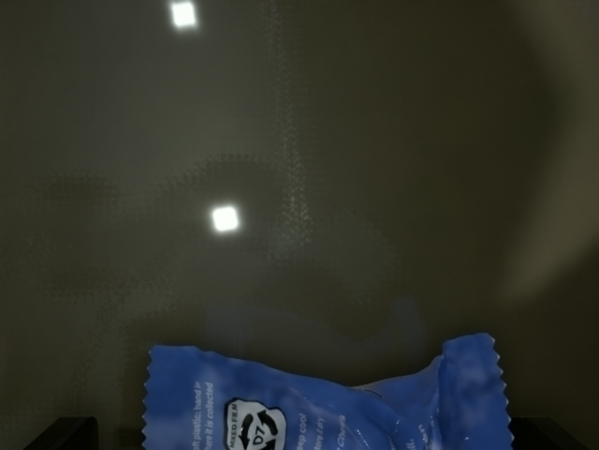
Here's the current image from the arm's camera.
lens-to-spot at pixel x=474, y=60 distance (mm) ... 84
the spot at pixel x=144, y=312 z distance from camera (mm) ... 81
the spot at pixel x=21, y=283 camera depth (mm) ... 81
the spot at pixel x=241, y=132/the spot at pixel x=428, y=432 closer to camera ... spot at pixel x=428, y=432
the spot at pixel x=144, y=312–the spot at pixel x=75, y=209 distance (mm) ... 31
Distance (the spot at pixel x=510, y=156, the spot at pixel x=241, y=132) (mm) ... 68
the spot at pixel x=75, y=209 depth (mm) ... 82
